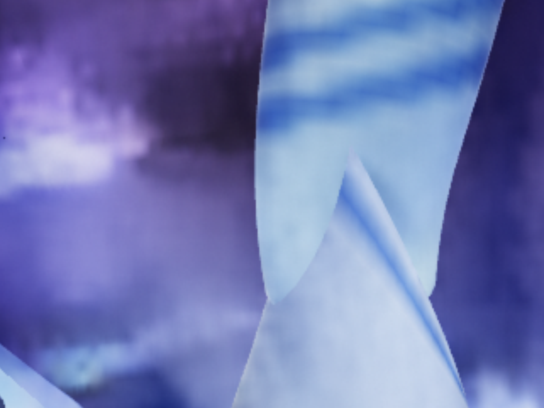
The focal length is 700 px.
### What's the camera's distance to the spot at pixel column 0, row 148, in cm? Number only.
19.5

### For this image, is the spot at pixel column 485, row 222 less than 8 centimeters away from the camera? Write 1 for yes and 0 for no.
0

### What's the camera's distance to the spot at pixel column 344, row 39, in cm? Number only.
10.4

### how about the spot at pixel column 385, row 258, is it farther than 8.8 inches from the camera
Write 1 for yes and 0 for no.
0

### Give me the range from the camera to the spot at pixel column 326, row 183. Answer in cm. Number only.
10.7

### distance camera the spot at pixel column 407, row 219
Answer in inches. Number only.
4.3

